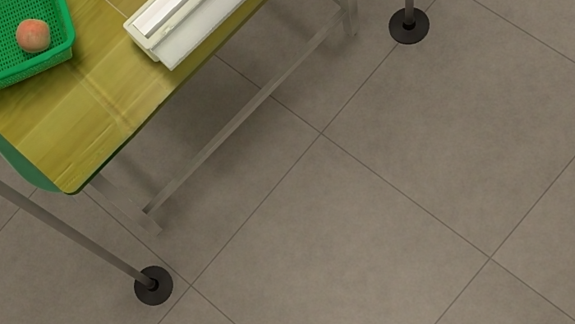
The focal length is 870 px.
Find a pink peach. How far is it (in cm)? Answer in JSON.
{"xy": [33, 37], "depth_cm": 199.6}
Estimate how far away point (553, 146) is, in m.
2.451
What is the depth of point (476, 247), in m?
2.428
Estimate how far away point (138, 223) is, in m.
2.483
